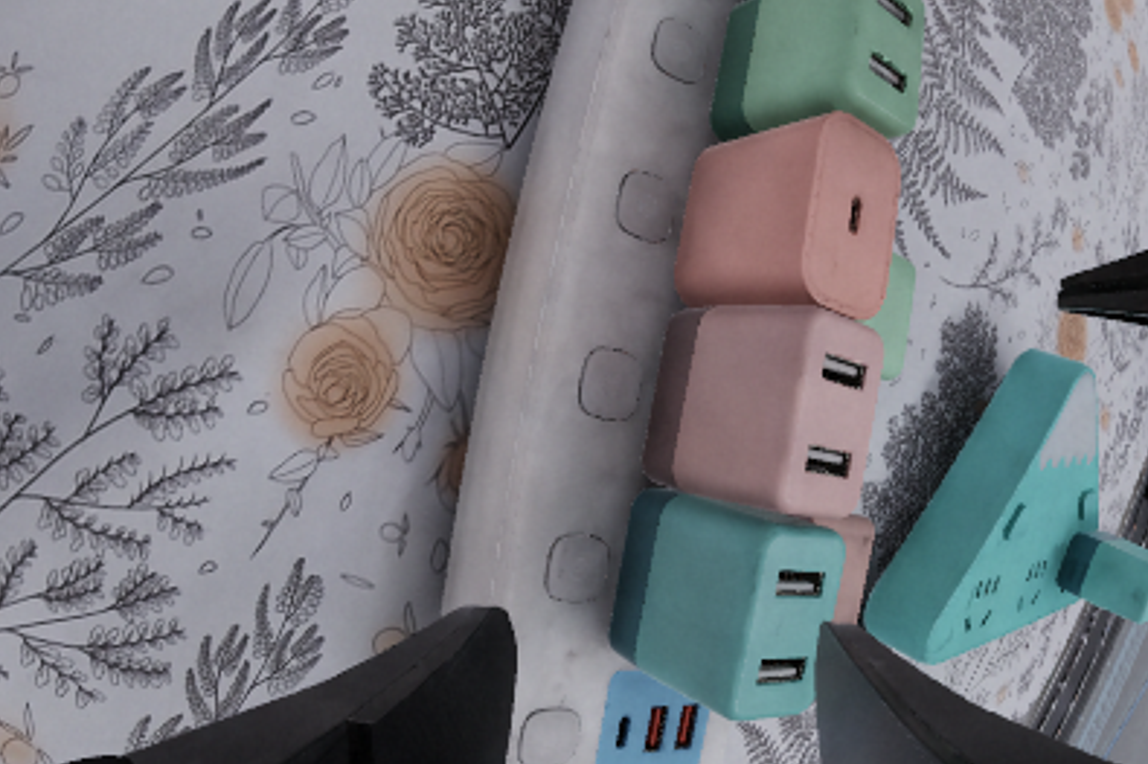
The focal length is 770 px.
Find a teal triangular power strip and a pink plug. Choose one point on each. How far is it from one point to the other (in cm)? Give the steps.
Teal triangular power strip: pixel (1018, 515), depth ≈ 26.5 cm
Pink plug: pixel (800, 422), depth ≈ 14.3 cm
Difference across the image ≈ 10.7 cm
Depth difference = 26.5 − 14.3 = 12.2 cm
Distance = √(difference across the image² + depth difference²) = √(10.7² + 12.2²) = 16.2 cm
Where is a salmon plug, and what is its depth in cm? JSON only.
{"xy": [760, 216], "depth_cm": 15.7}
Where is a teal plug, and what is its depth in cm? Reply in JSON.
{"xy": [1111, 579], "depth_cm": 28.8}
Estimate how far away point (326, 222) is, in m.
0.158
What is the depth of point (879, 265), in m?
0.160
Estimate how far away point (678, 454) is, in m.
0.164
